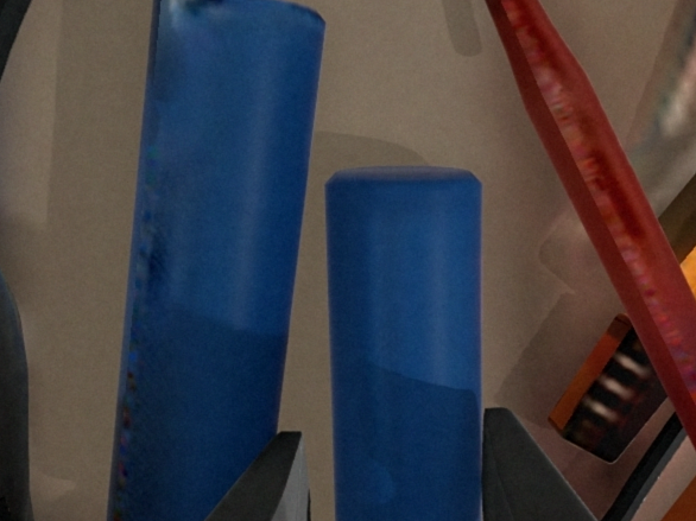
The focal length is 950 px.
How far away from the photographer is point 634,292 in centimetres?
10.6

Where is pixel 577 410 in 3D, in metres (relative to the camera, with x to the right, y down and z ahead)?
(0.029, 0.019, 0.119)

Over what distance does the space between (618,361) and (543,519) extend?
1.68 inches

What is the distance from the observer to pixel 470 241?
10.8 cm

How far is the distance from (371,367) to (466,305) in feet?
0.042

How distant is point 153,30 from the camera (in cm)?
10.1

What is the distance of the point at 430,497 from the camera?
11.1 cm

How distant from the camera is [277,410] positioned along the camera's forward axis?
0.111 metres

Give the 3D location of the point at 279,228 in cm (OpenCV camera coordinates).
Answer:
(-0.7, -0.3, 10.3)

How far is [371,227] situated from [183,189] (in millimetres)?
20

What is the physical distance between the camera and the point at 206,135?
0.322 feet

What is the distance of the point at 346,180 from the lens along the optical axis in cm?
10.7

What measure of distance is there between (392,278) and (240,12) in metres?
0.032

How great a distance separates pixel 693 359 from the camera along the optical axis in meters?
0.105

